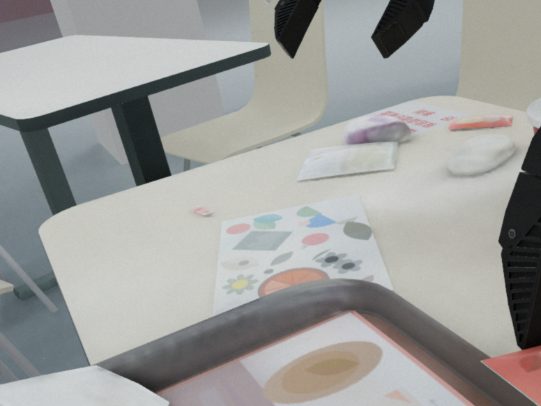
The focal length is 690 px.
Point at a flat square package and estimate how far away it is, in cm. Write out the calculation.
Pixel: (358, 163)
Endpoints: (303, 165), (396, 153)
Size in pixels = sqrt((396 - 303)^2 + (165 - 153)^2) = 94 px
Real size ≈ 11.2 cm
Depth = focal length * real size / size in pixels = 690 * 11.2 / 94 = 82.2 cm
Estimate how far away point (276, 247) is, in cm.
63.9
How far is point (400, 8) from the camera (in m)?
0.606
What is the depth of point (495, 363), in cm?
29.1
